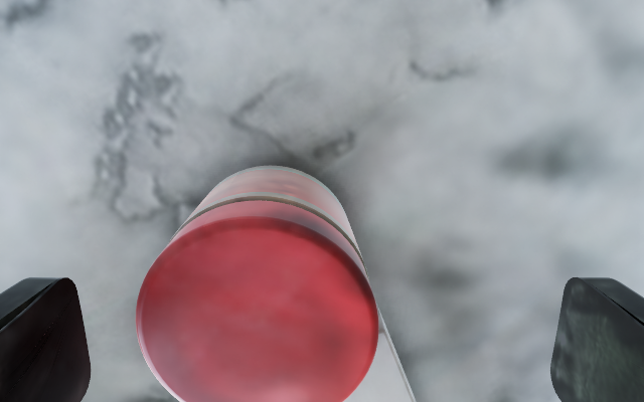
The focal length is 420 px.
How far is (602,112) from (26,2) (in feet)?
0.52

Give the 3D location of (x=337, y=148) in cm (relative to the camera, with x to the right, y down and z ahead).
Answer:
(0.4, -1.5, 11.9)

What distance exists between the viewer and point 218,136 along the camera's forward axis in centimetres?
11.8

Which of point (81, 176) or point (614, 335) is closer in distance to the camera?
point (614, 335)

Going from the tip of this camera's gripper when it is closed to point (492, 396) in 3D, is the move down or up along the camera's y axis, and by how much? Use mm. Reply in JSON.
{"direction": "down", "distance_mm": 48}

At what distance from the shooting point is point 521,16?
0.366 feet

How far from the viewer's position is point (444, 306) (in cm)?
13.3

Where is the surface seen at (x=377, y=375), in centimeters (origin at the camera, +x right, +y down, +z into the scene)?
(1.6, 5.0, 11.9)

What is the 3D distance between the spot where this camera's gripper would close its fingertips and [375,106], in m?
0.06

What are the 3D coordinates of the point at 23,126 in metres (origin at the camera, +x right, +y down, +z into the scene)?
(-0.082, -0.021, 0.115)

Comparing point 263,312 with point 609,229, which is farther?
point 609,229

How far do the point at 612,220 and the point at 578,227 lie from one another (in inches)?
0.41

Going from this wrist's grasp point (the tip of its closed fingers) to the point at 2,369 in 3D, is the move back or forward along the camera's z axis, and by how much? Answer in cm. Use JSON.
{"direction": "back", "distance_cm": 2.9}

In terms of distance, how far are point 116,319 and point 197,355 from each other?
0.07 m

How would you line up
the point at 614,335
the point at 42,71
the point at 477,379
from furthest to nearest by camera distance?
the point at 477,379, the point at 42,71, the point at 614,335

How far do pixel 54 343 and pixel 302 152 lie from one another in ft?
0.25

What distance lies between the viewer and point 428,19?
11.1 centimetres

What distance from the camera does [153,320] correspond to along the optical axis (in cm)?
7.4

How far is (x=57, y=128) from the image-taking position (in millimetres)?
116

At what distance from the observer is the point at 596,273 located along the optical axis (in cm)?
13.2

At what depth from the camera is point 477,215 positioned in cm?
12.6

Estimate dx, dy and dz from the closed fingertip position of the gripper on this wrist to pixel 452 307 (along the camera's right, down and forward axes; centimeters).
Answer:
(4.2, 1.5, 5.2)

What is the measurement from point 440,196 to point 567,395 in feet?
0.21

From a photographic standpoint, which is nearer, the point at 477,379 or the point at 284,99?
the point at 284,99

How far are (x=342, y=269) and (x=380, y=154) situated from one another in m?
0.06

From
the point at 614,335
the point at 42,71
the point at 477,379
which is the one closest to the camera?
the point at 614,335

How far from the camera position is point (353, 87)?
115 millimetres
